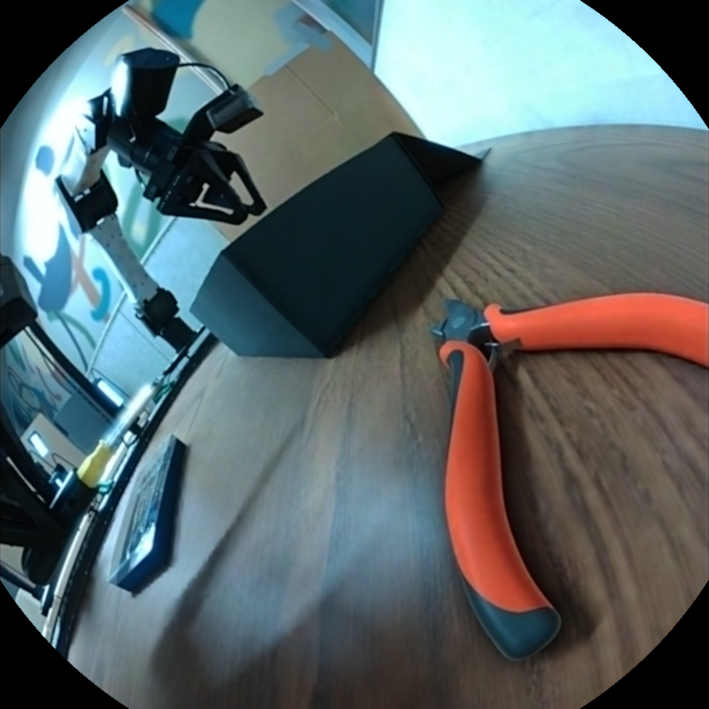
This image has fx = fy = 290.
The distance from the camera to the spot at 266,273 comes out to 13.9 centimeters.
The front-to-back separation from the spot at 475,283 back to the dark open box at 336,242 is 4.7 centimeters.
Of the spot at 419,100 and the spot at 379,346, the one farther from the camera is the spot at 419,100.
The camera sees the spot at 122,385 at a depth of 146.8 centimeters.
The real-world distance between the spot at 237,435 and the dark open box at 336,242 is approximately 13.3 centimeters.
